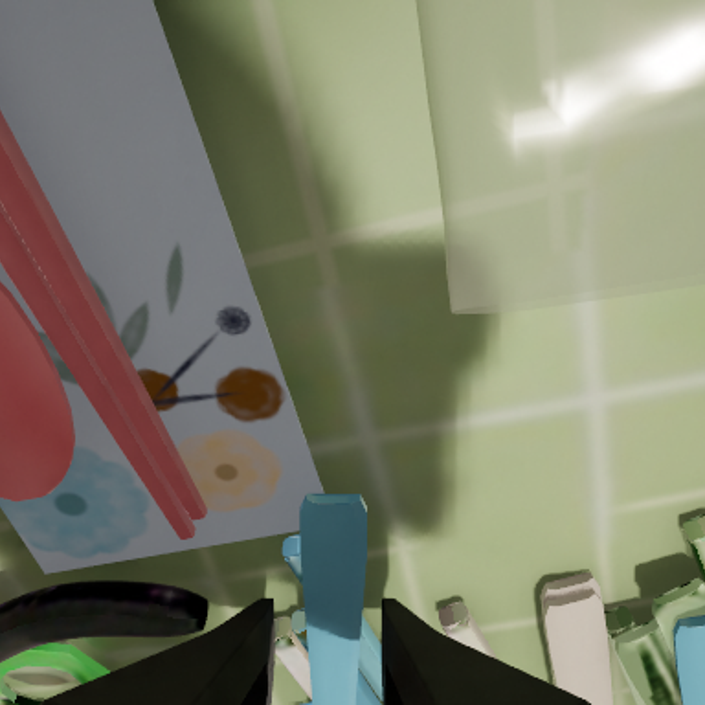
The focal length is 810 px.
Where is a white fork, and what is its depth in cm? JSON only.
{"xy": [566, 623], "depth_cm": 17.3}
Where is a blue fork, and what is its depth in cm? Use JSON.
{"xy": [340, 625], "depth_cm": 16.9}
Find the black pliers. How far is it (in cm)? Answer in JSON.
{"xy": [122, 610], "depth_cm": 15.9}
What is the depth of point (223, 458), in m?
0.15
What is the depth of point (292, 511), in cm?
15.9
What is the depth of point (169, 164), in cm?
11.9
